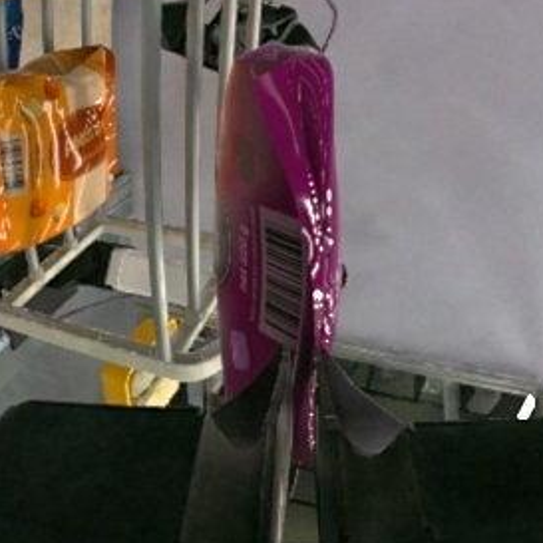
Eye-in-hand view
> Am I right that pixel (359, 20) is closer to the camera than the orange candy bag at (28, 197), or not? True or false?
false
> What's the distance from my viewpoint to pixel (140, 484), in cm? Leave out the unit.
3.3
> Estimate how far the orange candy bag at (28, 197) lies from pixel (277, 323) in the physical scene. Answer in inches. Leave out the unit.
9.5
